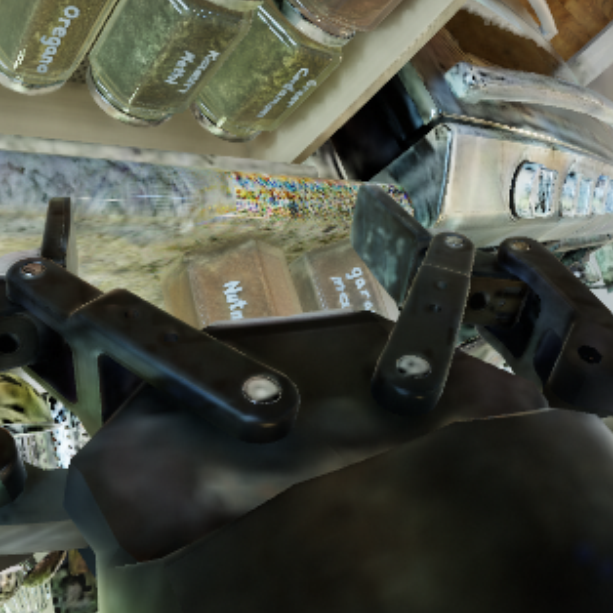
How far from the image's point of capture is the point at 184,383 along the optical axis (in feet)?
0.26

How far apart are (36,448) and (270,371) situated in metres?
0.61

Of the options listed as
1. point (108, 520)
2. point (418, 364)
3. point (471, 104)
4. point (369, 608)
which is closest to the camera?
point (369, 608)

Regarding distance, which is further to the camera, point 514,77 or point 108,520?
point 514,77

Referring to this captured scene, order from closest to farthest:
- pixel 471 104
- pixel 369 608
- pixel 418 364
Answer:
1. pixel 369 608
2. pixel 418 364
3. pixel 471 104

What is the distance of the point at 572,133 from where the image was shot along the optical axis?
590mm

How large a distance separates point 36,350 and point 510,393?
95 mm

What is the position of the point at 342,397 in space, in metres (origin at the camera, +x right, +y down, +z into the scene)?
(0.006, 0.015, 0.090)

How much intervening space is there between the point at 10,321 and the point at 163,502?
0.185 ft

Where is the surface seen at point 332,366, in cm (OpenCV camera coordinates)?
(0.5, 1.0, 9.6)

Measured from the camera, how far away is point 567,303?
4.61 inches

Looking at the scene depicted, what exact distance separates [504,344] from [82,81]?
0.33 metres

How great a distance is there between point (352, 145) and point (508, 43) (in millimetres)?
320

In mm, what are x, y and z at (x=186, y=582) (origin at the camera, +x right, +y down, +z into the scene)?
(-9, 27, 47)

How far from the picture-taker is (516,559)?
40 millimetres

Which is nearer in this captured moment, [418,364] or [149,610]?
[149,610]

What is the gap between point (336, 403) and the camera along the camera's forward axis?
8.9cm

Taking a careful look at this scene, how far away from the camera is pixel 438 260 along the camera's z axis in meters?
0.13

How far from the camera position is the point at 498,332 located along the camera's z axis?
145 mm

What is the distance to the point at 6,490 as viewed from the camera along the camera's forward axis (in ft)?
0.22

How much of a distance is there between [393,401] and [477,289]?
6.2 centimetres

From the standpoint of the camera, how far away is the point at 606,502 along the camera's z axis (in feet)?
0.15

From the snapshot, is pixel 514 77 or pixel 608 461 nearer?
pixel 608 461
